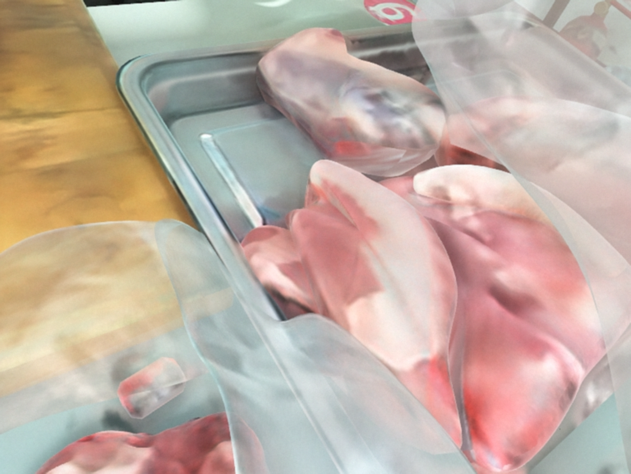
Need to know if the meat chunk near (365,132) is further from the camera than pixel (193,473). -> yep
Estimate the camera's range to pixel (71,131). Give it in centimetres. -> 26.0 centimetres
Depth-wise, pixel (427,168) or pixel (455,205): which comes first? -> pixel (455,205)
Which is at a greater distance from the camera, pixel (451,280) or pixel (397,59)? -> pixel (397,59)
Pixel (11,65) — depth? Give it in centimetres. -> 28.2 centimetres
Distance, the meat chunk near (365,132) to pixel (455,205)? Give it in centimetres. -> 7.3 centimetres
